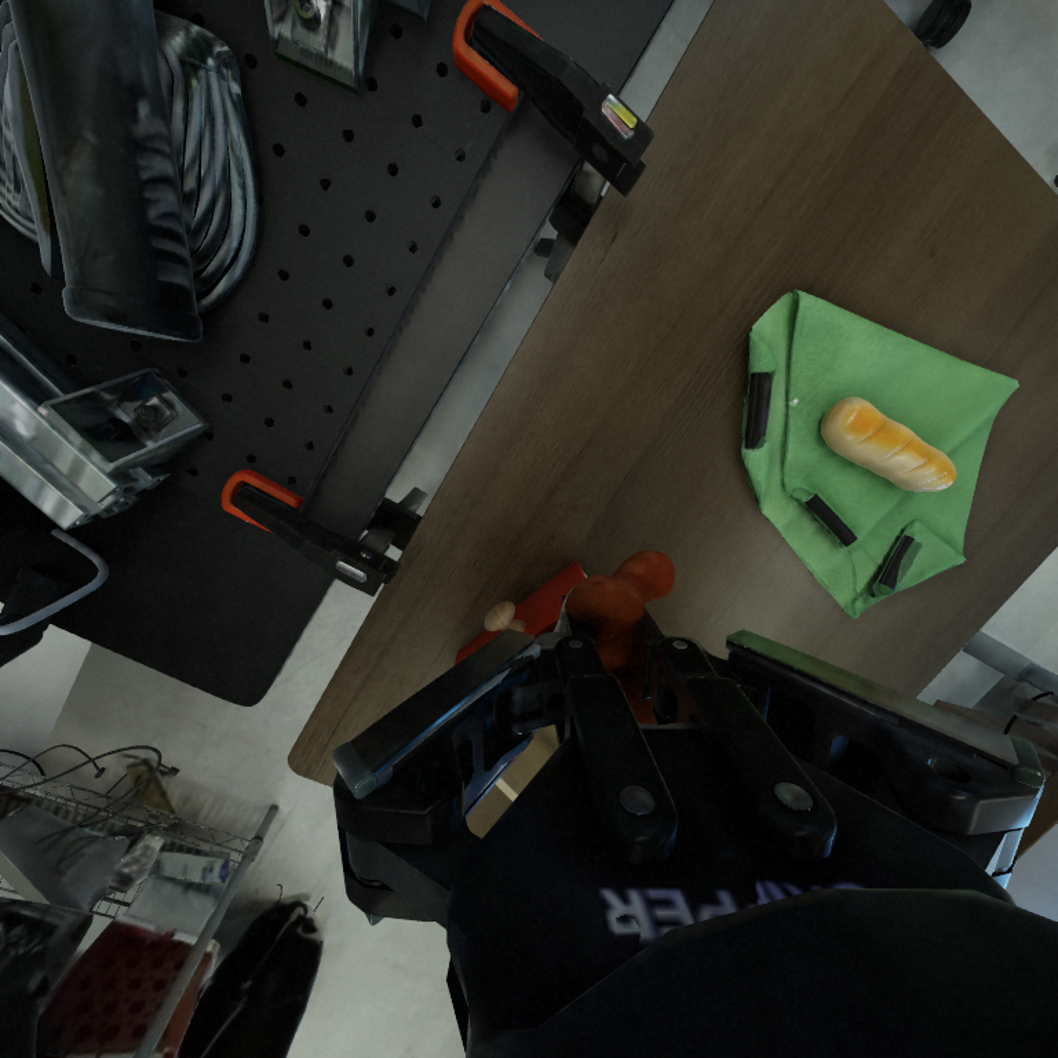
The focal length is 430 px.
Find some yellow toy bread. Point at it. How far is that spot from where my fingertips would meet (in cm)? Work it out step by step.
Where the fingertips would meet: pixel (599, 618), depth: about 17.1 cm
Yellow toy bread: pixel (842, 427), depth: about 27.2 cm
Ahead = object depth - fingertip depth = 27.2 - 17.1 = 10.1 cm
Right of the fingertips: about 17.1 cm
Down from the fingertips: about -9.9 cm
Straight-line distance = sqrt(ahead^2 + right^2 + down^2) = sqrt(10.1^2 + 17.1^2 + (-9.9)^2) = 22.2 cm
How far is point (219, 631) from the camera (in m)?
0.299
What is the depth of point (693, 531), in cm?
31.6
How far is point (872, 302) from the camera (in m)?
0.281
